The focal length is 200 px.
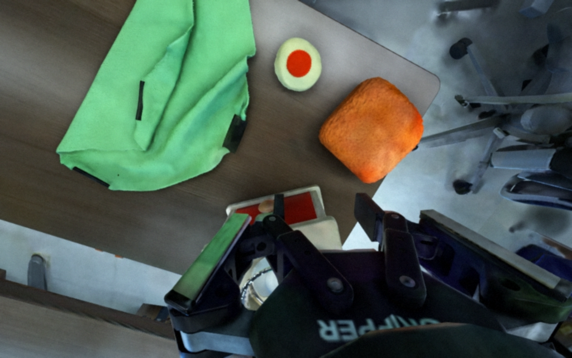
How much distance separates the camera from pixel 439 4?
82.5 centimetres

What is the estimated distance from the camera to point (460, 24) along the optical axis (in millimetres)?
849

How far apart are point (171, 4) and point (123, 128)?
0.164 m

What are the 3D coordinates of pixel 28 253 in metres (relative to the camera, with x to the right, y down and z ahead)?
(-1.501, 0.434, 1.188)

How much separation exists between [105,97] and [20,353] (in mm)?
321

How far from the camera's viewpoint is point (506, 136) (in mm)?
593

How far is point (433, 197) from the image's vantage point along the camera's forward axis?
1117 millimetres

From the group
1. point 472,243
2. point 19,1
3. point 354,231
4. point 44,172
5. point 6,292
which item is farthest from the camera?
point 354,231

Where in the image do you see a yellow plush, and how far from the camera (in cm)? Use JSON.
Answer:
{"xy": [302, 69], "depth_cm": 23.0}

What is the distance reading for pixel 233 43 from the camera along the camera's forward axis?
24.8 cm

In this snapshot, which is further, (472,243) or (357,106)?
(357,106)

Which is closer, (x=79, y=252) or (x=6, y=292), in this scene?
(x=6, y=292)

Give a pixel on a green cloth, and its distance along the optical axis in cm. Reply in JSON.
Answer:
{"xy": [144, 125], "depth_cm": 26.5}

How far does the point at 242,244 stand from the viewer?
11.2 centimetres

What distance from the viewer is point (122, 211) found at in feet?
1.057

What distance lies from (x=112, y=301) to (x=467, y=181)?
224.6 centimetres

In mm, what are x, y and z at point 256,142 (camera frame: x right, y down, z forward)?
(-42, -52, 289)

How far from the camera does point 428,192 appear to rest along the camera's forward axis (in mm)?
1106

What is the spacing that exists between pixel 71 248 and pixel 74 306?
55.58 inches
